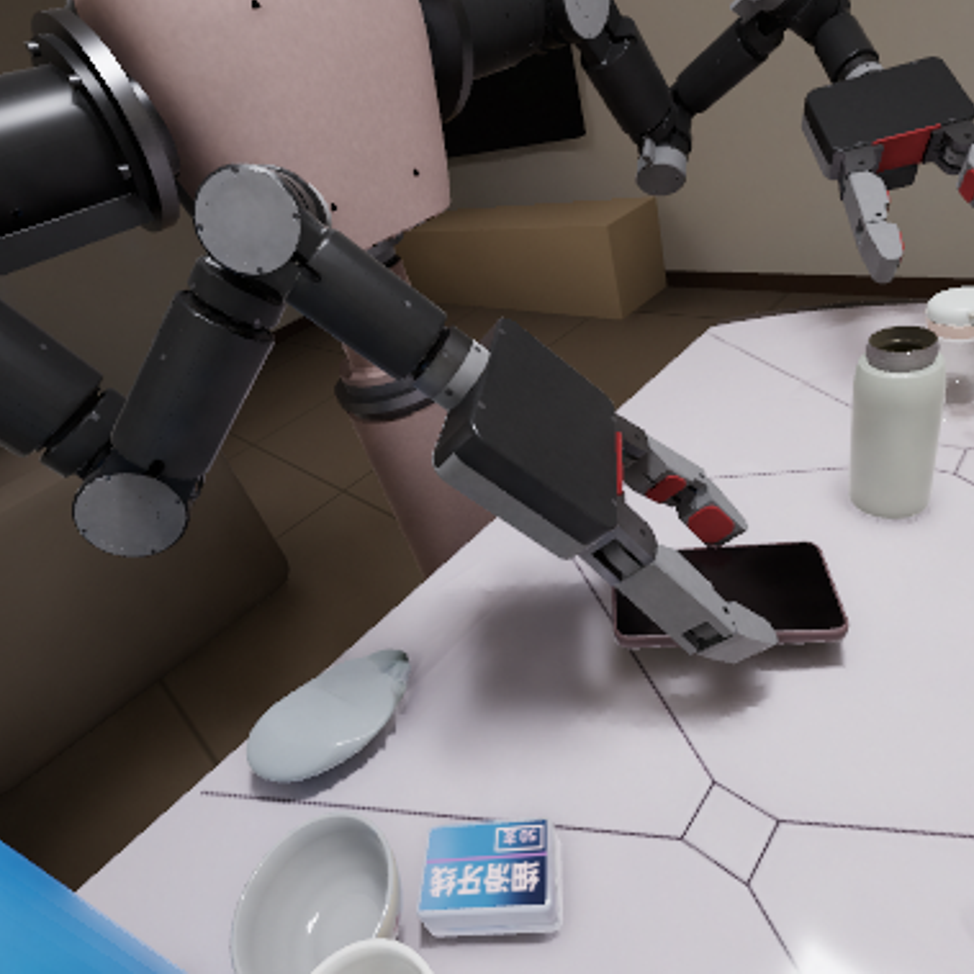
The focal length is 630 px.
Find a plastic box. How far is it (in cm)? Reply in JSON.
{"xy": [469, 880], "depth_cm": 37.4}
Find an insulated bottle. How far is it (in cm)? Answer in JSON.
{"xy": [908, 404], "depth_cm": 49.1}
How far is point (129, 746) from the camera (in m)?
1.560
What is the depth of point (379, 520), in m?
2.094
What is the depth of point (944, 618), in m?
0.468
